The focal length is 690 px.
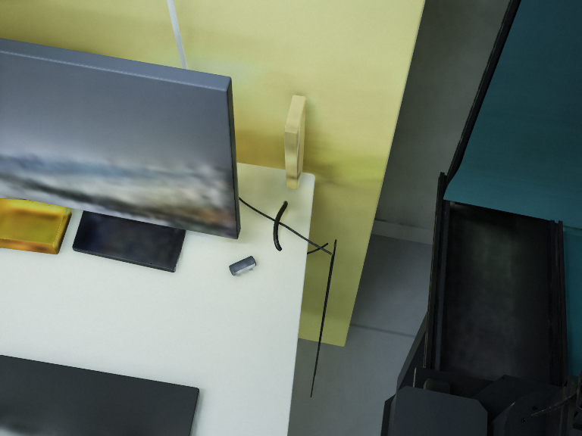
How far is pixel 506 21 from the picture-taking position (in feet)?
2.79

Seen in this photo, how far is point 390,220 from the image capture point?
6.239 feet

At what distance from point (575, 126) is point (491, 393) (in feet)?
1.26

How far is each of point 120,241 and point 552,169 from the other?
67.1 cm

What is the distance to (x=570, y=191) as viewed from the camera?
1056mm

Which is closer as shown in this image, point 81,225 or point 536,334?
point 536,334

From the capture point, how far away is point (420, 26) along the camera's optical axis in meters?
1.34

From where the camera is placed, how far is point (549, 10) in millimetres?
805

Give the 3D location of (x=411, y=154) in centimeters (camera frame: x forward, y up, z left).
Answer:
(165.6, 15.4, -29.1)

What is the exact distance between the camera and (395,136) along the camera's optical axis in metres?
1.62

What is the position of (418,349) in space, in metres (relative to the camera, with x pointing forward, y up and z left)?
(1.449, -0.277, -0.269)

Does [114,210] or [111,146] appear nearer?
[111,146]

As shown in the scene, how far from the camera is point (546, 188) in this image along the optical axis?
3.474ft

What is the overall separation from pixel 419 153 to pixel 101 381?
981mm

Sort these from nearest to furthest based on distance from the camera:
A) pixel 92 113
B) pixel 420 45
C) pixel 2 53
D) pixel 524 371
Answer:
pixel 2 53 → pixel 92 113 → pixel 524 371 → pixel 420 45

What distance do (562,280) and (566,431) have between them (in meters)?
0.36

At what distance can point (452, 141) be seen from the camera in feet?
5.22
